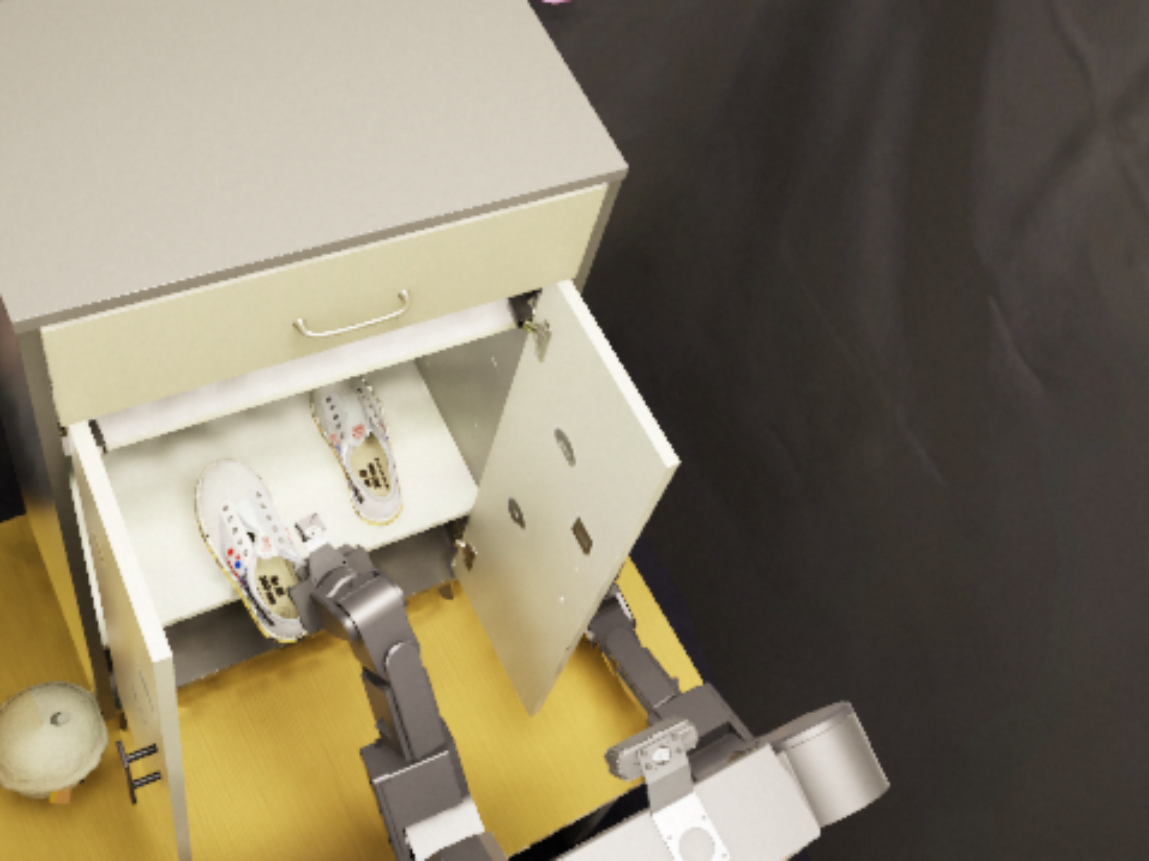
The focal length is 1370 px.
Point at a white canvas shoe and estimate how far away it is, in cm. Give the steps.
Location: (260, 545)
Edge pixels: (211, 463), (296, 640)
Apparent size = √((296 - 211)² + (640 - 463)²) = 196 px
True size ≈ 24.6 cm
Distance = focal length · true size / apparent size = 1370 · 24.6 / 196 = 171.9 cm
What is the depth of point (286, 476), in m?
1.83
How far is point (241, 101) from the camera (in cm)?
120.5
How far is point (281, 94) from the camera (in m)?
1.22
